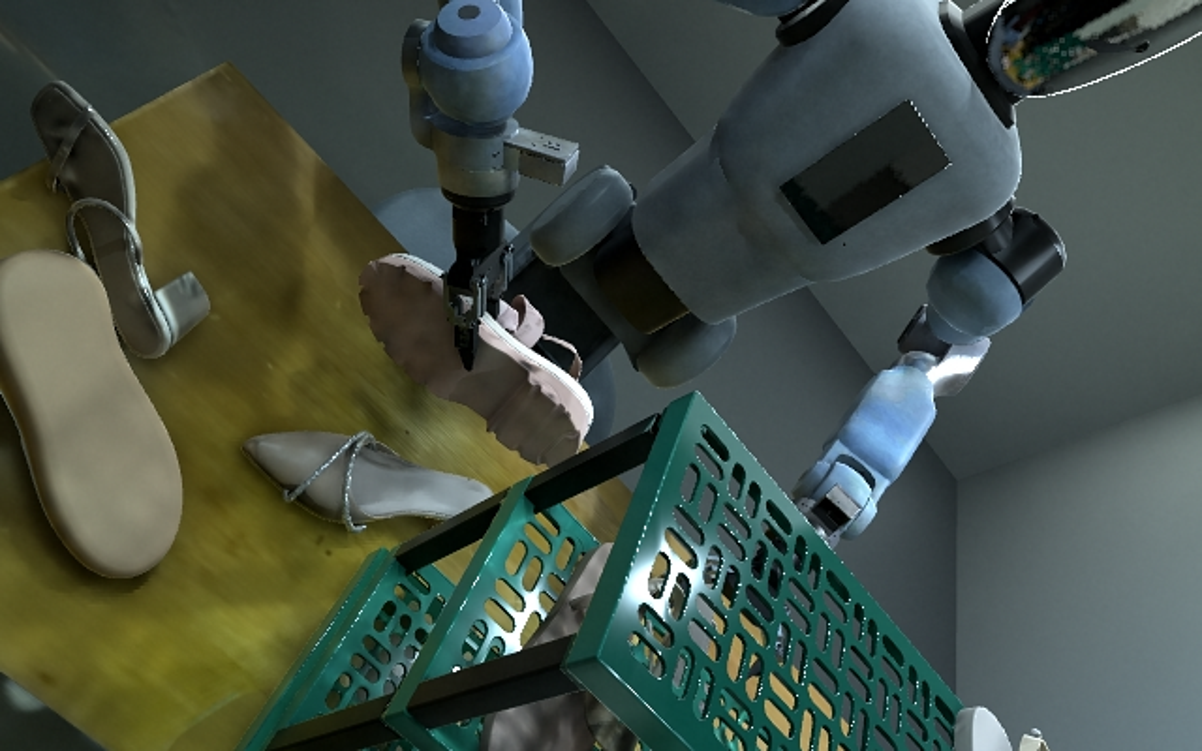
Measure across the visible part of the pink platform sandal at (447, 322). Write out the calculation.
Actual span ≈ 27.8 cm
Edge pixels: (367, 264), (589, 425)
Span in pixels = √((589 − 367)² + (425 − 264)²) = 274 px
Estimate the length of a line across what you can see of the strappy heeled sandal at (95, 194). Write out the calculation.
Actual span ≈ 25.5 cm
Edge pixels: (38, 92), (178, 341)
Span in pixels = √((178 − 38)² + (341 − 92)²) = 286 px
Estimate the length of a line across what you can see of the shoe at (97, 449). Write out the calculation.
Actual span ≈ 28.0 cm
Edge pixels: (26, 251), (142, 573)
Span in pixels = √((142 − 26)² + (573 − 251)²) = 342 px
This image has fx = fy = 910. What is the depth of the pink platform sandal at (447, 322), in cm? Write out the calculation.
Depth = focal length × actual span / span in pixels = 910 × 27.8 / 274 = 92.3 cm
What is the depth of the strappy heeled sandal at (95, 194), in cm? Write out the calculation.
Depth = focal length × actual span / span in pixels = 910 × 25.5 / 286 = 81.1 cm
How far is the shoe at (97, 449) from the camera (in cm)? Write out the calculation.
Depth = focal length × actual span / span in pixels = 910 × 28.0 / 342 = 74.5 cm
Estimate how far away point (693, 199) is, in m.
0.974
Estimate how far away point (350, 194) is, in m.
1.152
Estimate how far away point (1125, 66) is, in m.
0.793
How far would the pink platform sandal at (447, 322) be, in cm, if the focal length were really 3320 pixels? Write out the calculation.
Depth = focal length × actual span / span in pixels = 3320 × 27.8 / 274 = 336.8 cm
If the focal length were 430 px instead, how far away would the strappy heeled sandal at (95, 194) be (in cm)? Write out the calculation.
Depth = focal length × actual span / span in pixels = 430 × 25.5 / 286 = 38.3 cm
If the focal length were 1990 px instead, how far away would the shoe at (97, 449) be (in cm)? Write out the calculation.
Depth = focal length × actual span / span in pixels = 1990 × 28.0 / 342 = 162.9 cm
